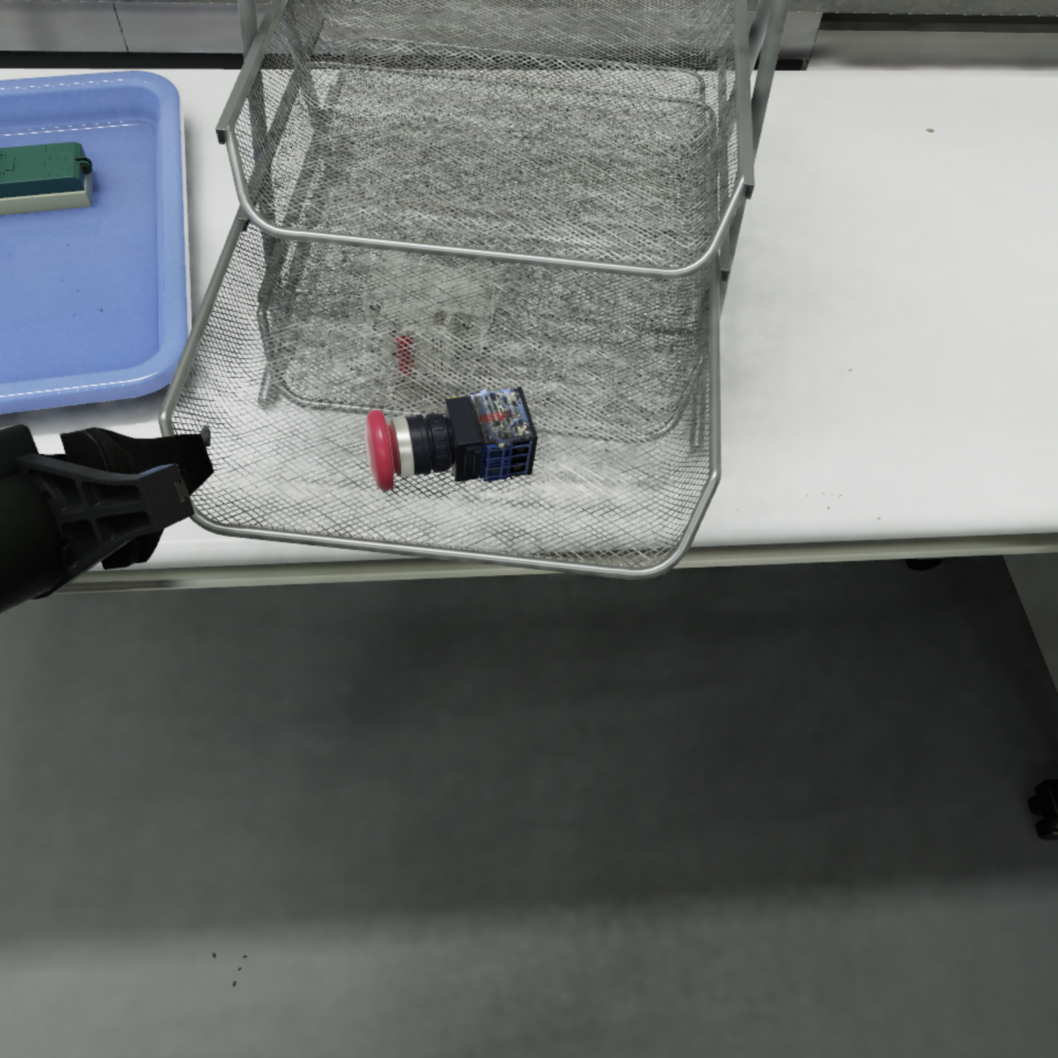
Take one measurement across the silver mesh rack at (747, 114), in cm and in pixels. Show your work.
Real size ≈ 27.6 cm
Opposite edges: (230, 228), (725, 299)
Apparent size = √((725 - 230)² + (299 - 228)²) = 500 px
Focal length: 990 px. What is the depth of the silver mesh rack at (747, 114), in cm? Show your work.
Distance from the camera = focal length × real size / apparent size = 990 × 27.6 / 500 = 54.6 cm
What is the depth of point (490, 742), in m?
1.345
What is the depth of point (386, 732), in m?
1.345
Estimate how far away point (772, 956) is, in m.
1.216
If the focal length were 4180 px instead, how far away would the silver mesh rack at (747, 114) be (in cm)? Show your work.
Distance from the camera = focal length × real size / apparent size = 4180 × 27.6 / 500 = 230.7 cm
